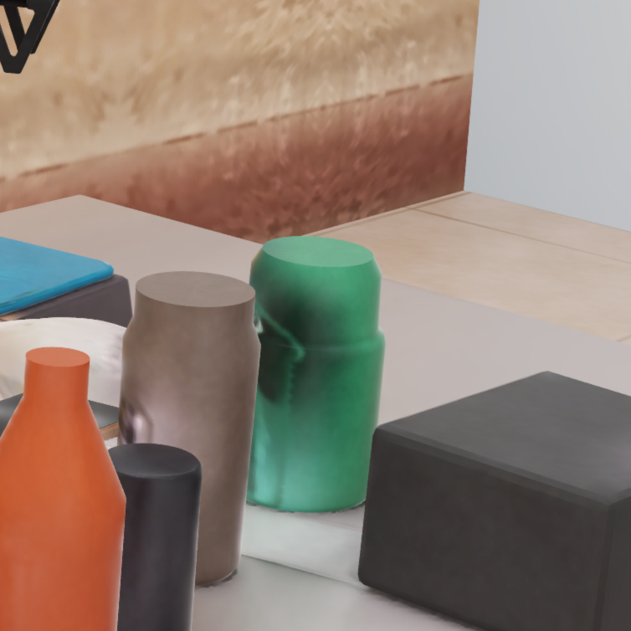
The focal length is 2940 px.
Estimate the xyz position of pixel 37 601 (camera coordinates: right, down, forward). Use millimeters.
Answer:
(-147, 151, 1550)

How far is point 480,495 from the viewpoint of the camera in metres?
1.81

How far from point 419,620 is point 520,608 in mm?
73

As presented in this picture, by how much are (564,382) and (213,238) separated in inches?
30.41

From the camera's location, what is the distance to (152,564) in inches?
67.33

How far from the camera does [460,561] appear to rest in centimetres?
183.1

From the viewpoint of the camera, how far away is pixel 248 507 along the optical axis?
6.629 feet

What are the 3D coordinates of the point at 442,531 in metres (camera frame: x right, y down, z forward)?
(0.079, 0.135, 1.836)

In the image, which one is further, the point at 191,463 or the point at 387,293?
the point at 387,293

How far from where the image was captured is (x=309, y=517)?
201.1 cm

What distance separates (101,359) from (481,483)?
407 mm

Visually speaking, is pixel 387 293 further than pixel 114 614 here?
Yes

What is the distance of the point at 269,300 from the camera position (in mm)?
1990

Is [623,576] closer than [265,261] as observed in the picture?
Yes

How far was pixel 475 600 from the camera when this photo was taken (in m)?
1.83

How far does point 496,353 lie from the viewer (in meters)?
2.42

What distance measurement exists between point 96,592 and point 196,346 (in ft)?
0.95
